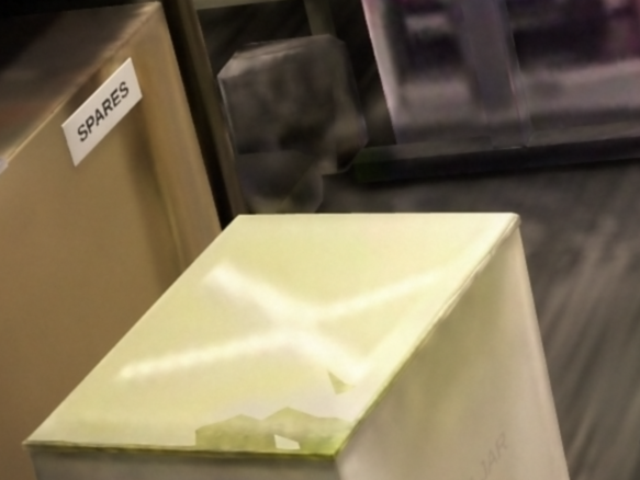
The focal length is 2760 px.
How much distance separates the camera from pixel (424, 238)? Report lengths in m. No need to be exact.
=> 1.0 metres
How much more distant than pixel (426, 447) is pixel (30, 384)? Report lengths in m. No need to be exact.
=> 0.7 metres
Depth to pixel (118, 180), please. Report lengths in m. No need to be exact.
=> 1.7 metres
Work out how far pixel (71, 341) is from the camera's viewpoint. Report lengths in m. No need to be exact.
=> 1.6 metres
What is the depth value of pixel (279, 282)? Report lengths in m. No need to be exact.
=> 1.0 metres
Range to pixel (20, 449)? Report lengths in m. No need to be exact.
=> 1.6 metres
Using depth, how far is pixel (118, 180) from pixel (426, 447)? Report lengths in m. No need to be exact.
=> 0.8 metres
